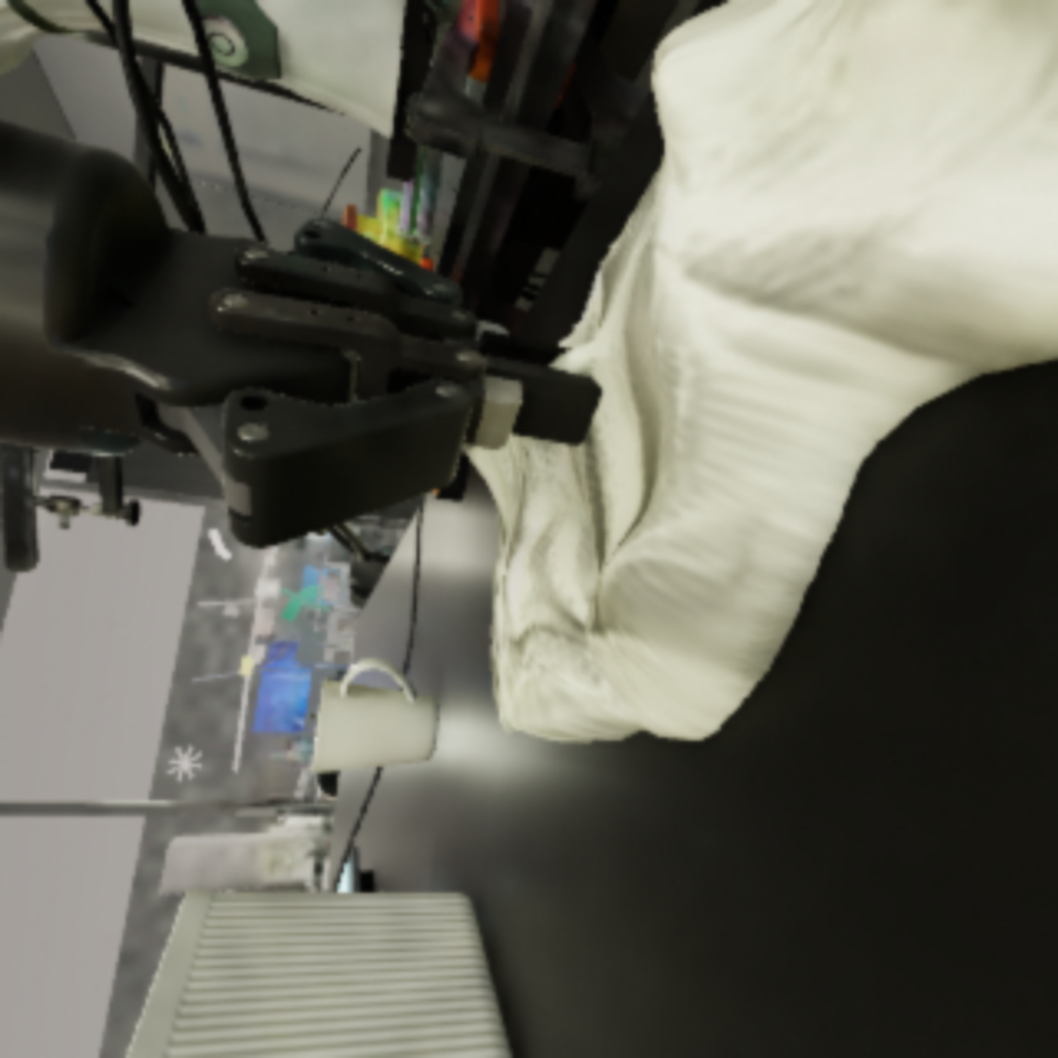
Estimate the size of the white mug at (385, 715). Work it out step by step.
Real span ≈ 10.9 cm
Endpoints: (318, 715), (438, 715)
Apparent span = 438 − 318 = 120 px
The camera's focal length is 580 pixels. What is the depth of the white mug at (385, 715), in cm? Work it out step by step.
Distance from the camera = focal length × real span ÷ apparent span = 580 × 10.9 ÷ 120 = 52.7 cm
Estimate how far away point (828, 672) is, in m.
0.13
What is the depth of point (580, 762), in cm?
24.5
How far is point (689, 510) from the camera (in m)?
0.14
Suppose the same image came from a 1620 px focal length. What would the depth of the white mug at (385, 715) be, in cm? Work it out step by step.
Distance from the camera = focal length × real span ÷ apparent span = 1620 × 10.9 ÷ 120 = 147.2 cm
